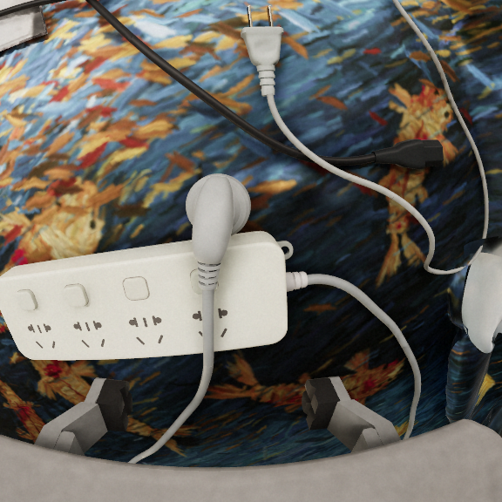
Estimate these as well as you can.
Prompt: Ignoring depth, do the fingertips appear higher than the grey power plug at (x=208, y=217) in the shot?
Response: no

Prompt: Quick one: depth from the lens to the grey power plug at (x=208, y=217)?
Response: 14.6 cm

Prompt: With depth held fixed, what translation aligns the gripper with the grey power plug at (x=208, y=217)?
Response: left: 0.4 cm, then up: 6.6 cm

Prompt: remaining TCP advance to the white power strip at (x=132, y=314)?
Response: 6.6 cm

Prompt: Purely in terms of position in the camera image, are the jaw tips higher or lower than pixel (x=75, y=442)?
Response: higher

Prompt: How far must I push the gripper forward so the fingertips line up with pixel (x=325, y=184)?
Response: 9.3 cm

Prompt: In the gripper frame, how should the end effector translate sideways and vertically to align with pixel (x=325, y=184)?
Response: right: 7.2 cm, then up: 8.0 cm

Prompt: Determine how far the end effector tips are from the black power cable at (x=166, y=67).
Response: 16.8 cm

